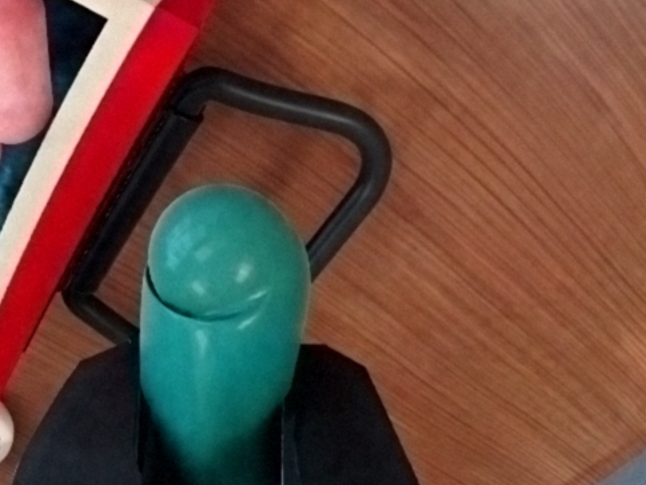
Nearer to camera: the point at 275,106, or the green cucumber toy at 198,317?
the green cucumber toy at 198,317
Tell me by how much the point at 355,139 is farther from the camera than the point at 187,210.
88 millimeters
which is nearer, the point at 386,269 or the point at 549,15
the point at 549,15
